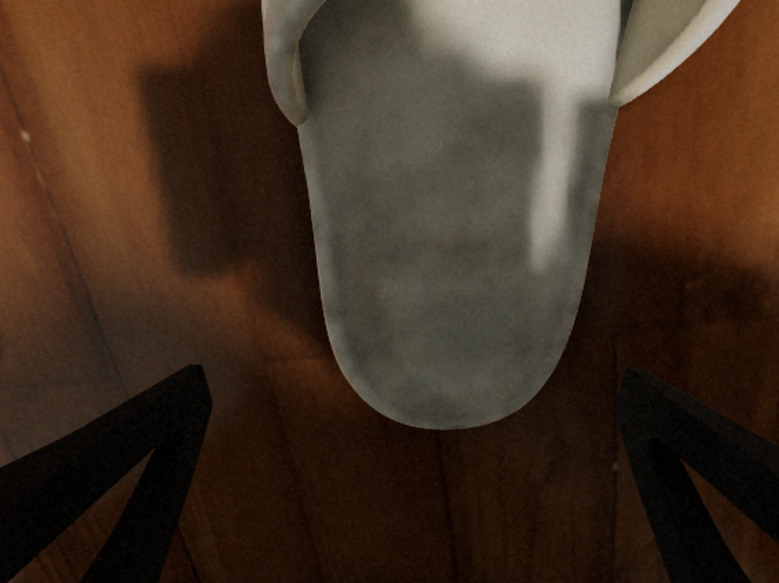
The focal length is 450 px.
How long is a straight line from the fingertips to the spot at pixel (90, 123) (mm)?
About 145 mm.
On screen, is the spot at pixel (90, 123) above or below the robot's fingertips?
Above.
